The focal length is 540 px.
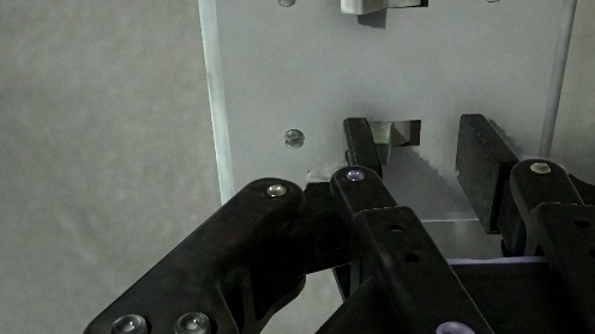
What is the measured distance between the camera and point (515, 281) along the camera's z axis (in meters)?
0.094

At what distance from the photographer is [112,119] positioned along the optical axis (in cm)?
18.1

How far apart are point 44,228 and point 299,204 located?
0.405 feet

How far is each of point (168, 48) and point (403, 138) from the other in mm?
81

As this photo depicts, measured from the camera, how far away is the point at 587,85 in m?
0.173

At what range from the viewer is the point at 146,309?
3.45 inches

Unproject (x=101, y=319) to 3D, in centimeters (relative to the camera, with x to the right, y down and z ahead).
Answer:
(-3.1, 2.4, 8.6)

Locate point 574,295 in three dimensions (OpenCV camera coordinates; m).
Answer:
(0.043, 0.020, 0.083)

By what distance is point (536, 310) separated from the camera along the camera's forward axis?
0.087 meters

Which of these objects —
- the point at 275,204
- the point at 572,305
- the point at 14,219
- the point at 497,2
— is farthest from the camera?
the point at 14,219

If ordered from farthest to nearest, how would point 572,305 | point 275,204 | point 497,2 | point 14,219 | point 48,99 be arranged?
1. point 14,219
2. point 48,99
3. point 497,2
4. point 275,204
5. point 572,305

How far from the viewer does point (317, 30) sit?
0.162m

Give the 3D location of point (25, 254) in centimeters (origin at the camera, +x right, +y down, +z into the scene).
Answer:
(-10.1, 3.3, 20.6)

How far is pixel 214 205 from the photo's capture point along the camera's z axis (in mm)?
195

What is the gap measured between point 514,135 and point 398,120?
0.127ft

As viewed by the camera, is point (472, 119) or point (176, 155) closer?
point (472, 119)

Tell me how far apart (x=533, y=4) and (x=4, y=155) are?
0.178 m

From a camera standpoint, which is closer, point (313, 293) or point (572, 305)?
point (572, 305)

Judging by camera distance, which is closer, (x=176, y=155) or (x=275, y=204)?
(x=275, y=204)

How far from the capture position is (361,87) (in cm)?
17.0

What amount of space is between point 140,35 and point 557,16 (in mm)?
126

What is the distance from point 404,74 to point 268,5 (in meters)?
0.047

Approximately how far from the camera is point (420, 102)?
0.172 meters
